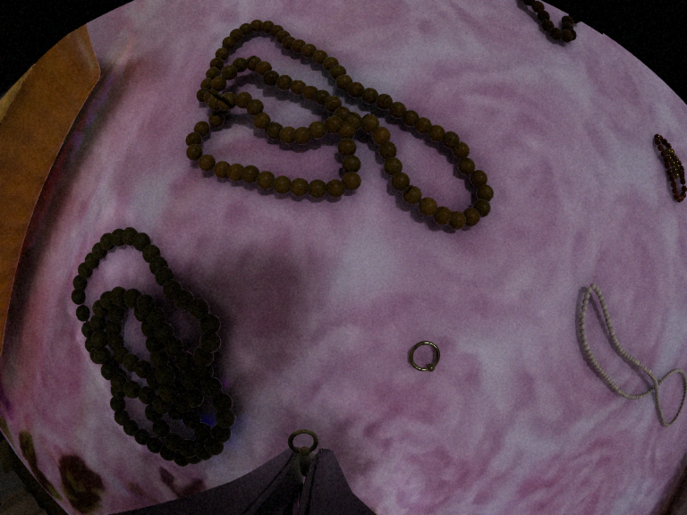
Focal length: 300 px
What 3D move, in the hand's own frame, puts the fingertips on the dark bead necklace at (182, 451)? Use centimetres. 5.9 centimetres to the left, then 2.1 centimetres down, then 2.2 centimetres forward
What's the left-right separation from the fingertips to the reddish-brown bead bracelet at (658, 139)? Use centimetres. 23.2 centimetres to the right
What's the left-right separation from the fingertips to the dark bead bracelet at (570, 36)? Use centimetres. 15.8 centimetres to the right
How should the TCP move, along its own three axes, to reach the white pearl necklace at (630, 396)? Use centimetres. 17.8 centimetres to the right, then 1.8 centimetres down, then 2.8 centimetres forward
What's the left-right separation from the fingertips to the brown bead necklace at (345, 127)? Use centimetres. 1.2 centimetres to the right
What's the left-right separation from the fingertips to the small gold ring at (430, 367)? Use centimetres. 4.5 centimetres to the right
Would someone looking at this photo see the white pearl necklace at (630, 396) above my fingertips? yes
